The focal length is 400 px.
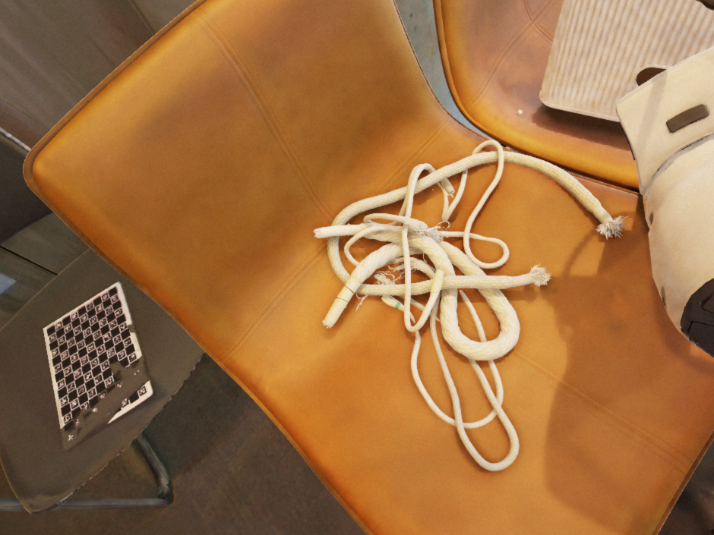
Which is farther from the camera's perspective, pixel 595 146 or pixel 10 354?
pixel 10 354

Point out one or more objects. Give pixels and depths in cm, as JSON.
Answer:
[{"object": "checkerboard calibration board", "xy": [67, 337], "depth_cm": 86.7}, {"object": "dark grey armchair", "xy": [173, 352], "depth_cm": 79.4}, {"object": "thick white rope", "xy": [507, 310], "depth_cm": 41.9}, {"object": "white cord", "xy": [473, 454], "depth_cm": 35.4}, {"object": "braided white rope", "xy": [606, 220], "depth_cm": 41.5}]

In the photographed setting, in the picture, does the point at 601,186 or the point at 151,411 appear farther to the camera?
the point at 151,411

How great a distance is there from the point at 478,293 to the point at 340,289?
160 mm

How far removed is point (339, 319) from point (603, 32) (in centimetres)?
39.8

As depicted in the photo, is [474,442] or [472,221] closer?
[474,442]

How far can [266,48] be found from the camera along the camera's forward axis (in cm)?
34.4

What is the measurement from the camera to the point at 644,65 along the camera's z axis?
39.1 centimetres

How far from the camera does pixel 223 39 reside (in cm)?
32.2

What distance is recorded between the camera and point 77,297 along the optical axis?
3.028 feet

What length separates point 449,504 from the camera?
348 mm

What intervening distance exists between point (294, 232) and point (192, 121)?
0.168m

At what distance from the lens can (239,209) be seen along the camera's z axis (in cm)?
39.1

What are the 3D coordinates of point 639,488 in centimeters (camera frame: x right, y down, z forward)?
(23.9, 18.8, 33.4)

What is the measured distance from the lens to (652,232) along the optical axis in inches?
9.17

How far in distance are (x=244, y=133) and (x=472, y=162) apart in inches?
10.78

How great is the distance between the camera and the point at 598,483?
1.121ft

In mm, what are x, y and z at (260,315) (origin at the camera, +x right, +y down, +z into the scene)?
(-107, 54, 442)
